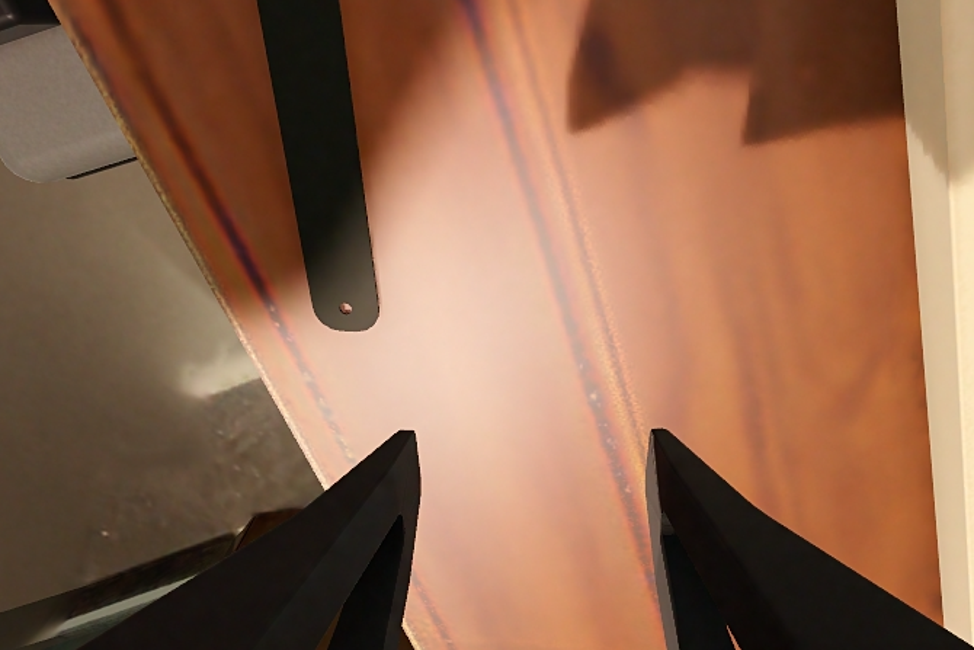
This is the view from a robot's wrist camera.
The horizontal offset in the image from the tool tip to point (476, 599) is twenty-six millimetres left.
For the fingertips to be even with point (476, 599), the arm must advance seventy-eight millimetres.
